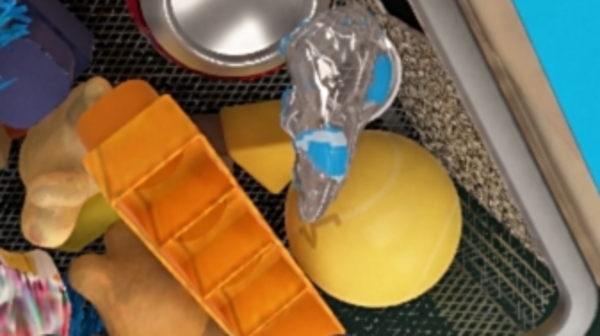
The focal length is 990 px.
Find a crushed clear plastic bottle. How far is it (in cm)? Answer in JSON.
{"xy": [324, 61], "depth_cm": 26.4}
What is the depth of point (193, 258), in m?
0.316
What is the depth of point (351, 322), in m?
0.397
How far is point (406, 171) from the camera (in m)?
0.317
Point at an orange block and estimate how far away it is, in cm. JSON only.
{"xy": [253, 271], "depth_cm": 33.6}
